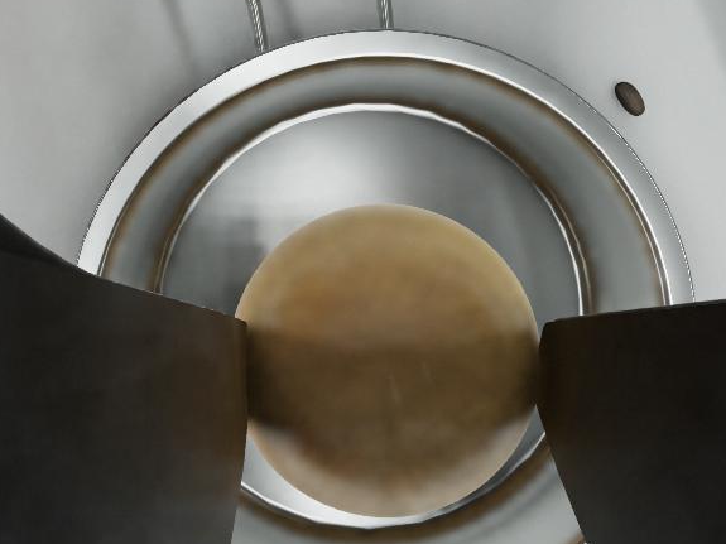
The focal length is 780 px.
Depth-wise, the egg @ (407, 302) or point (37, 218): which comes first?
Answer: The egg @ (407, 302)
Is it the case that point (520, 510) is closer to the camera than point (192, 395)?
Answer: No
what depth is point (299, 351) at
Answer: Approximately 89 mm
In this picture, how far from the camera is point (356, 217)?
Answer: Approximately 101 mm
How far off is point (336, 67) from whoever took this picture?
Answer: Approximately 121 mm
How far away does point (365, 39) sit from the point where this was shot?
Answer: Approximately 119 mm
